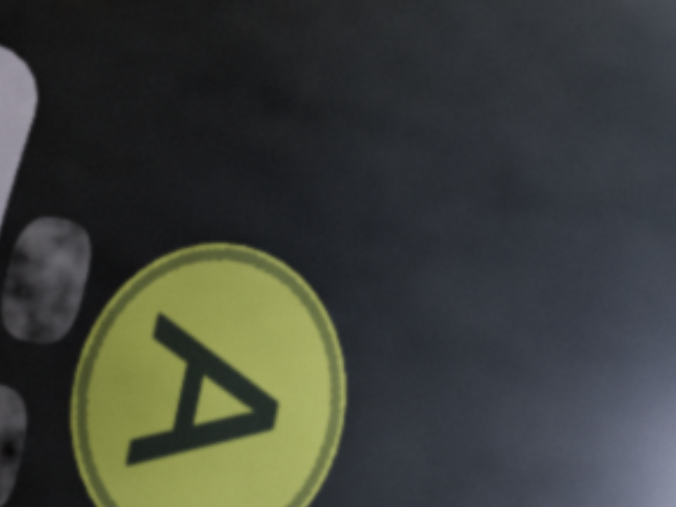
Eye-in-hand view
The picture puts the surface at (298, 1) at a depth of 0.16m.
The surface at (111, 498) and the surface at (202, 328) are 0.02m apart.
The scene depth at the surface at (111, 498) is 0.14m.
